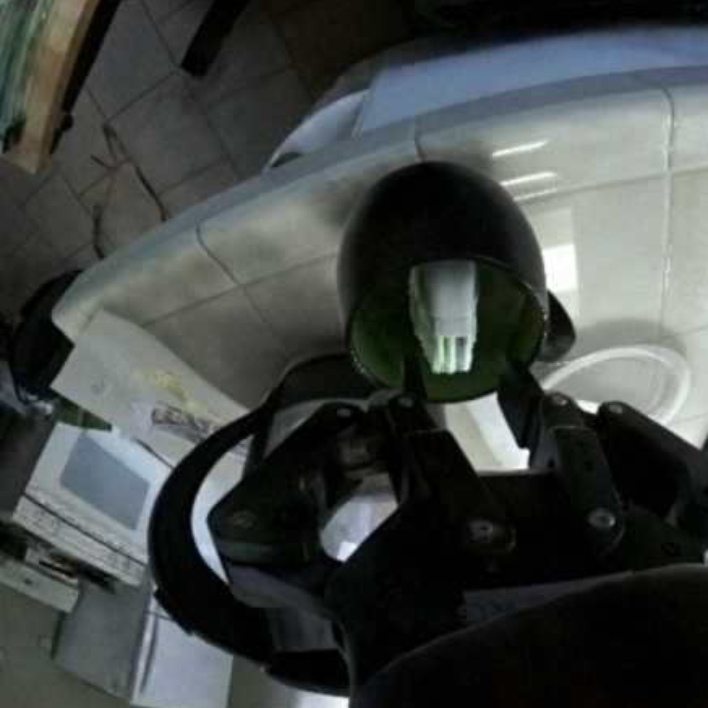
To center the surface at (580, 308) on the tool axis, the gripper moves 117 millimetres right and 12 millimetres down.
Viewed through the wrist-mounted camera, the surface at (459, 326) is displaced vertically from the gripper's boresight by 19 millimetres up.
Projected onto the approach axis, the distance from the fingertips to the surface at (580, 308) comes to 134 millimetres.
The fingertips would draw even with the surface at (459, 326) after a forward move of 5 millimetres.
